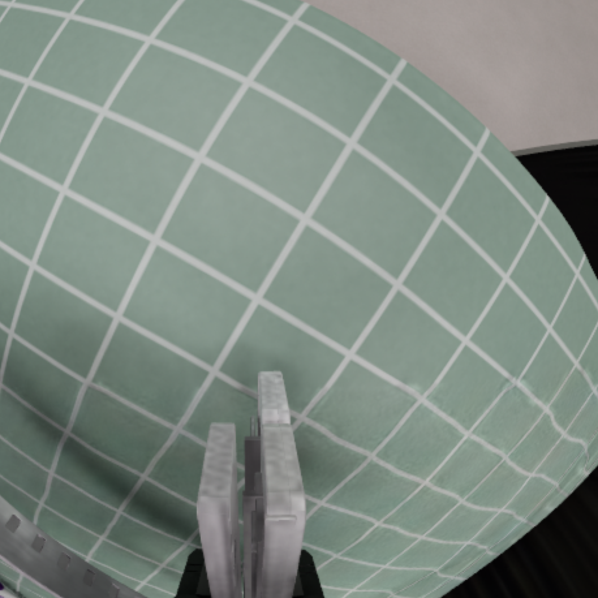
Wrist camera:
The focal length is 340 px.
distance from camera to the spot at pixel column 580, row 179?
Answer:
52.0 cm
i need the depth for the spot at pixel column 227, row 597
Answer:
5.4 cm
the spot at pixel column 246, row 538 further from lens than the spot at pixel column 576, row 189
Answer:
no
Depth reading at the spot at pixel column 296, row 467?
Answer:
5.9 cm
Which is nearest the camera out of the spot at pixel column 566, row 512 and the spot at pixel column 580, row 216?
Answer:
the spot at pixel column 566, row 512
Length of the straight line joining the spot at pixel column 296, row 467 and the spot at pixel column 227, row 597?
Answer:
3.7 cm
